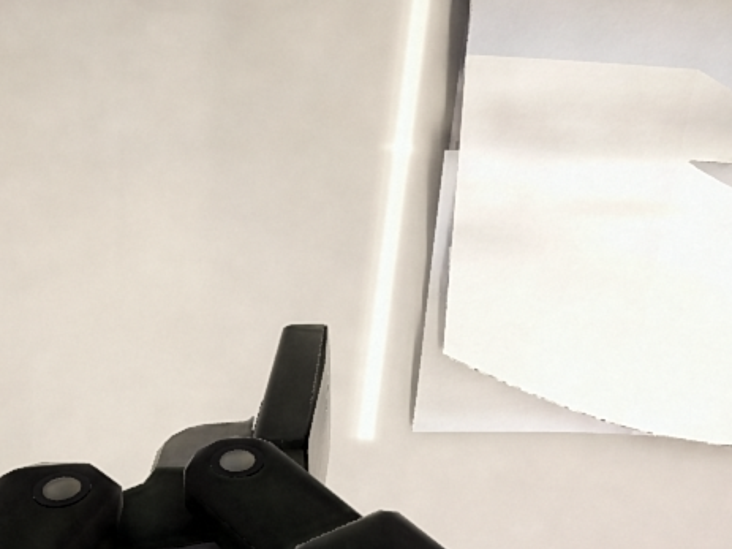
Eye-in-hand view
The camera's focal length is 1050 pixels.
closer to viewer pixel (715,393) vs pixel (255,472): pixel (255,472)
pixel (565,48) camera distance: 10.3 inches
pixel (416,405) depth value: 12.1 inches
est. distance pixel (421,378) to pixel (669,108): 4.0 inches
